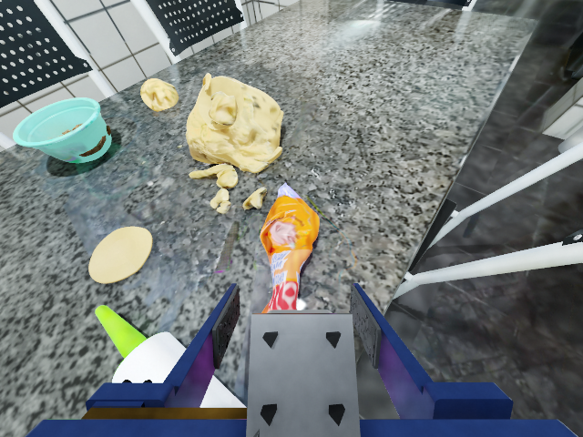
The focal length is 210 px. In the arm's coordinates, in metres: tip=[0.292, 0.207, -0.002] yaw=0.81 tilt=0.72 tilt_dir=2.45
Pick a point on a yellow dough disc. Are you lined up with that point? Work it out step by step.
Yellow dough disc: pixel (127, 251)
Going straight down, the gripper lands at: (297, 310)
Error right in the image ≈ -0.210 m
Error up in the image ≈ 0.070 m
Image right, in the arm's axes = (cos(yaw), sin(yaw)) = (cos(0.81), sin(0.81)) = (0.689, 0.724)
Image up, in the arm's axes = (-sin(yaw), cos(yaw)) = (-0.724, 0.689)
Move = error right × image right + error up × image up = -0.210 × (0.689, 0.724) + 0.070 × (-0.724, 0.689) = (-0.195, -0.104) m
New position = tip + move = (0.292, 0.207) + (-0.195, -0.104) = (0.097, 0.103) m
Length of the move = √((-0.195)² + (-0.104)²) = 0.221 m
Lined up (within 0.02 m)? 0.221 ≥ 0.02, so no
